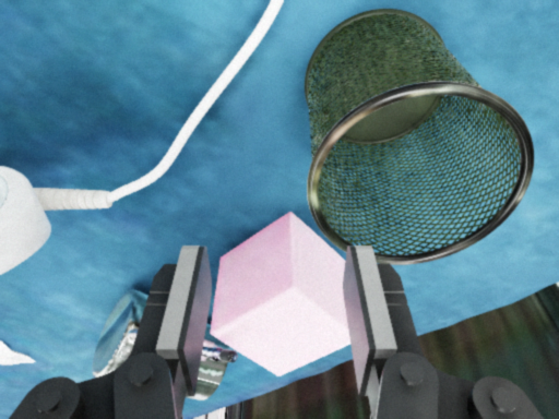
### How far does the white cloth near column 4, row 356 lie from the point of view of this shot? Reply in plain English.
The white cloth near column 4, row 356 lies at roughly 42.0 centimetres from the camera.

### How far does the pink cube near column 290, row 286 lie from the point of view of this shot? Reply in plain English.
The pink cube near column 290, row 286 lies at roughly 26.6 centimetres from the camera.

### How far does the spot at pixel column 285, row 261 lie from the point of view of this shot? Reply in plain English.
The spot at pixel column 285, row 261 lies at roughly 28.5 centimetres from the camera.

